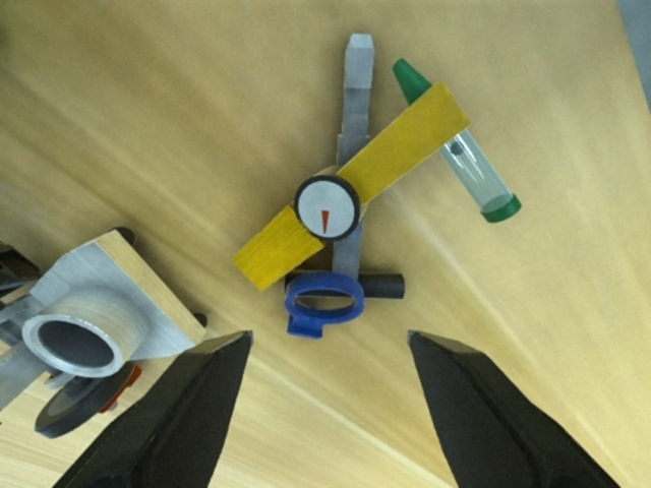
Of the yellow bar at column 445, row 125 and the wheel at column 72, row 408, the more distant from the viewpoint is the wheel.
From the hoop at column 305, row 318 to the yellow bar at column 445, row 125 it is 4 inches.
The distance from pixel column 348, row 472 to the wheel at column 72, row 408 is 10 inches.
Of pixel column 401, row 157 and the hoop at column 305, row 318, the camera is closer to pixel column 401, row 157.
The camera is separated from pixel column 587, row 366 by 7 inches.
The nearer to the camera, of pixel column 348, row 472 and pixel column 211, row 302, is pixel column 211, row 302.
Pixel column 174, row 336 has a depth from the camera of 5 inches.
